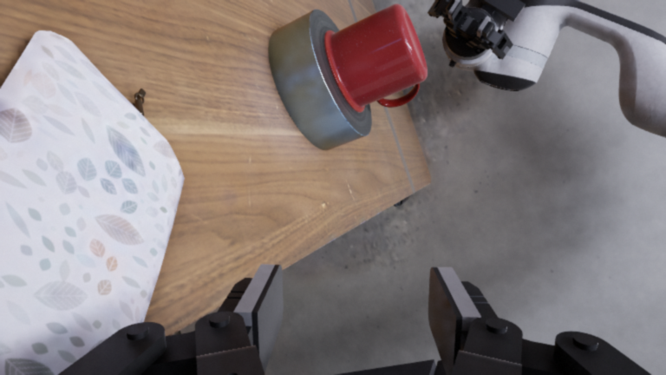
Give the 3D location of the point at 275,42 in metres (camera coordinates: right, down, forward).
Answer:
(-0.057, -0.143, 0.430)

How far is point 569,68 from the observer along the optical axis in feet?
2.927

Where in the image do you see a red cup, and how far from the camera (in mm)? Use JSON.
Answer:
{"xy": [379, 38], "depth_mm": 409}

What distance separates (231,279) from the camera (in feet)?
0.913

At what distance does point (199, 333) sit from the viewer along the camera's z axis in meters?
0.105

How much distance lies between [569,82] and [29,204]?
968mm

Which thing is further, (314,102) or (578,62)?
(578,62)

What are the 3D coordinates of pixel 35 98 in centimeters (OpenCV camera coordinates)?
(-12.6, -3.8, 18.5)

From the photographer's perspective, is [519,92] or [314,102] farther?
[519,92]

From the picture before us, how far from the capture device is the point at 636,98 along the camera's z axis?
669mm

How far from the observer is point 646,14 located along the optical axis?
838 millimetres

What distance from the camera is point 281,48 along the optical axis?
1.380ft

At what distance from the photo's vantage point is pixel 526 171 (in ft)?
3.073

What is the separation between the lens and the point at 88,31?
236 millimetres

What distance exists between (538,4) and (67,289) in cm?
79.4

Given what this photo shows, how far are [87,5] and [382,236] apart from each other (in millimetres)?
891

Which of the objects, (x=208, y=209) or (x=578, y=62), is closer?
(x=208, y=209)

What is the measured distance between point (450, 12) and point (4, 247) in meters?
0.551
